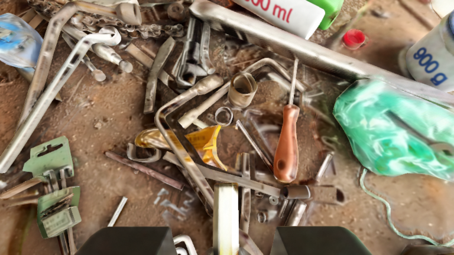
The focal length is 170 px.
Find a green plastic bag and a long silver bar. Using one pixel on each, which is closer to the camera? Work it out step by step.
Green plastic bag: pixel (383, 128), depth ≈ 22.3 cm
Long silver bar: pixel (338, 64), depth ≈ 26.9 cm
Compare the depths: 22.3 < 26.9
Closer: green plastic bag
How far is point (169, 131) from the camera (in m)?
0.219
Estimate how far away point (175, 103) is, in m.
0.233
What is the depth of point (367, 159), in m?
0.235
